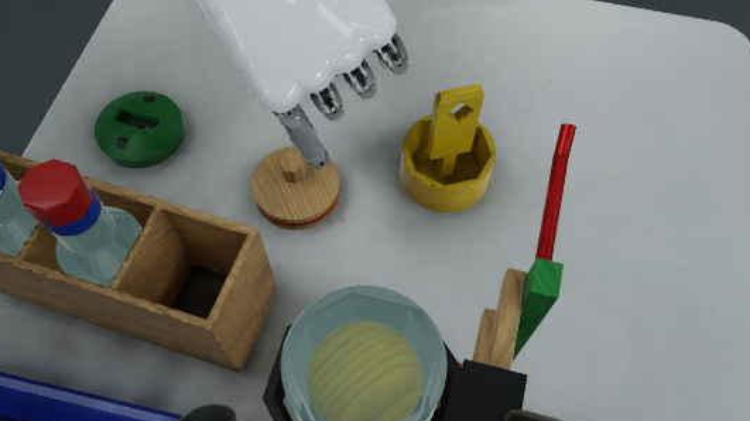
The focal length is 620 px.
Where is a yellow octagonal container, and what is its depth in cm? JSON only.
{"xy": [462, 149], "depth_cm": 43.6}
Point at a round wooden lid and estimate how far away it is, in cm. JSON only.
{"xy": [298, 191], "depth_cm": 43.5}
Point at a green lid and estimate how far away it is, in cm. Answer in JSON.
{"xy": [137, 110], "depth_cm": 47.2}
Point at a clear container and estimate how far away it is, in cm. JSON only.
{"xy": [359, 368], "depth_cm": 18.3}
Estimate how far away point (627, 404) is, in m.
0.40
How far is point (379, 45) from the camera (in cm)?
30.7
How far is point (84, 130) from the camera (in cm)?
48.5
